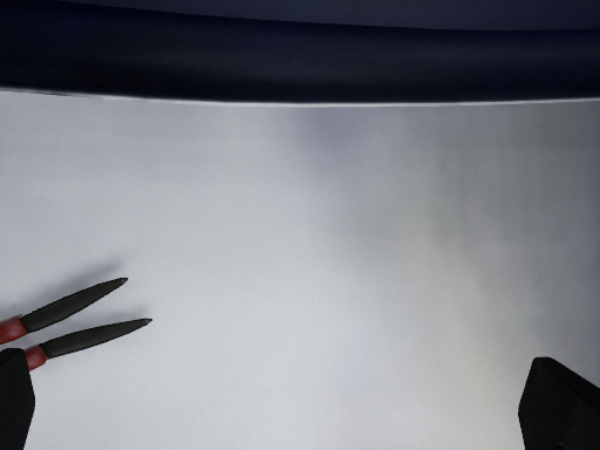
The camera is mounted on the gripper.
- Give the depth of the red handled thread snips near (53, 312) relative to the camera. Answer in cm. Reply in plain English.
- 19 cm or so.
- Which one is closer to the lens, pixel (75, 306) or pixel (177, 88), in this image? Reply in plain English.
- Should be pixel (177, 88).
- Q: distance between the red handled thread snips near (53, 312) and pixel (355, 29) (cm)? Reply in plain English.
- Looks like 14 cm.
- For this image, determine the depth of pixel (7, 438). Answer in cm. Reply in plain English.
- Somewhere near 10 cm.
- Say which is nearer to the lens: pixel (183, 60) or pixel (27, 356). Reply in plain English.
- pixel (183, 60)
